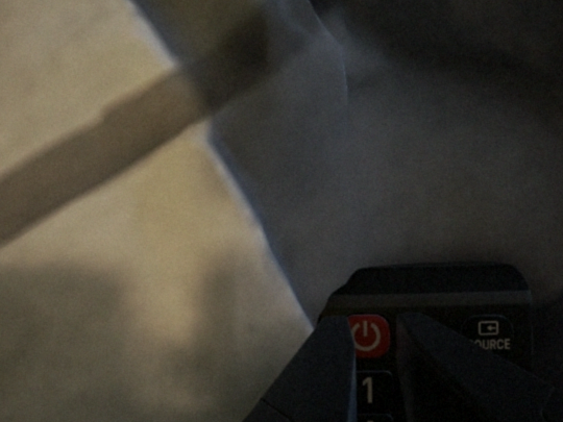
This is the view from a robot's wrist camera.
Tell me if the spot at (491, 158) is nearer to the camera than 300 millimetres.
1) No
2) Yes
2
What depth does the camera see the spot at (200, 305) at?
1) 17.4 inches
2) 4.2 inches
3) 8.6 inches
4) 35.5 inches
2
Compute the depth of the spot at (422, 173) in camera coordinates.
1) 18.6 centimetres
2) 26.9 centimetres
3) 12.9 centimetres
3
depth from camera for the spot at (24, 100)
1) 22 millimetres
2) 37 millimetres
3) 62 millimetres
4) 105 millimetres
4
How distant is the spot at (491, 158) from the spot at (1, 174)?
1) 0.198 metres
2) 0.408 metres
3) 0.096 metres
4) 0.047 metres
3
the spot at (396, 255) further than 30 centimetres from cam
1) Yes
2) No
2
